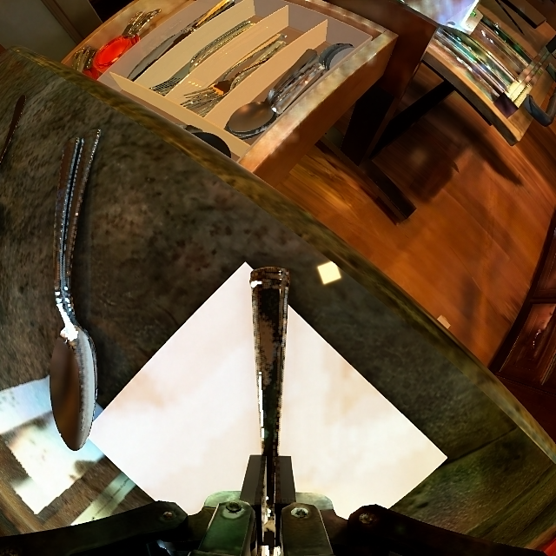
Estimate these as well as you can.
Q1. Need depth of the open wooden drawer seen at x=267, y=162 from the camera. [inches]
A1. 9.5 inches

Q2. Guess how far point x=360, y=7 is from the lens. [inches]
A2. 9.2 inches

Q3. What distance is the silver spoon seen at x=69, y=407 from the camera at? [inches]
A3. 4.4 inches

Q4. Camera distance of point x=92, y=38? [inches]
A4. 10.5 inches

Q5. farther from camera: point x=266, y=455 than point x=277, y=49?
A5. No

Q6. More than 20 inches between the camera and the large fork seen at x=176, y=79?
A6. No

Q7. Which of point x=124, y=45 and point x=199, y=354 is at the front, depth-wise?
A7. Point x=199, y=354

